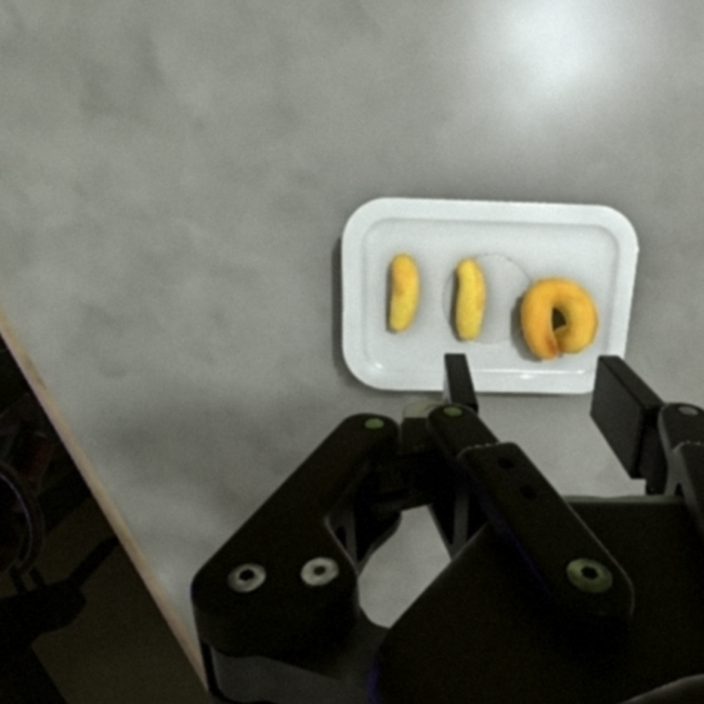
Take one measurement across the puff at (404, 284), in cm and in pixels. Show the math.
Physical size ≈ 4.1 cm
Endpoints: (402, 331), (406, 253)
Apparent size = √((406 − 402)² + (331 − 253)²) = 78 px
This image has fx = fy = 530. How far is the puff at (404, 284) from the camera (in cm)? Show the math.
Depth = focal length × physical size ÷ apparent size = 530 × 4.1 ÷ 78 = 27.9 cm
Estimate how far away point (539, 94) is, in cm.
29.6
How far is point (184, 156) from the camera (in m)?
0.298
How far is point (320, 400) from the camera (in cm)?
33.8
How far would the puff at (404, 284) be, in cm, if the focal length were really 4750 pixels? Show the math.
Depth = focal length × physical size ÷ apparent size = 4750 × 4.1 ÷ 78 = 249.7 cm
